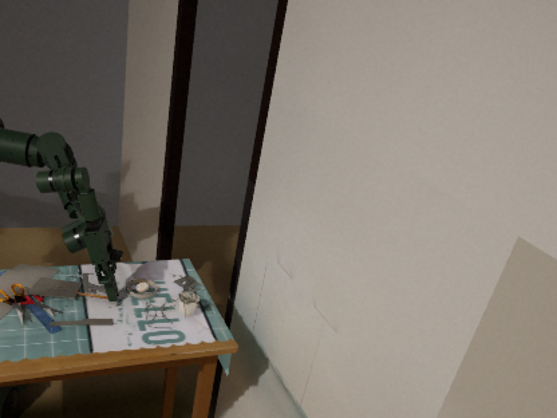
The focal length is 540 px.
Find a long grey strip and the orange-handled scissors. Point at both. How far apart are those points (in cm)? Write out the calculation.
Long grey strip: at (101, 322), depth ≈ 141.4 cm
Orange-handled scissors: at (7, 298), depth ≈ 142.3 cm
Offset in the image plane ≈ 25.9 cm
Depth offset = 142.3 - 141.4 = 0.9 cm
Total distance = √(offset in the image plane² + depth offset²) = √(25.9² + 0.9²) = 25.9 cm
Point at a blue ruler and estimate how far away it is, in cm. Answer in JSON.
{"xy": [44, 320], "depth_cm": 138.1}
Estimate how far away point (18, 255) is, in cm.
313.4
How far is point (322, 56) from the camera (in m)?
1.25
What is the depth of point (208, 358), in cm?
144.3
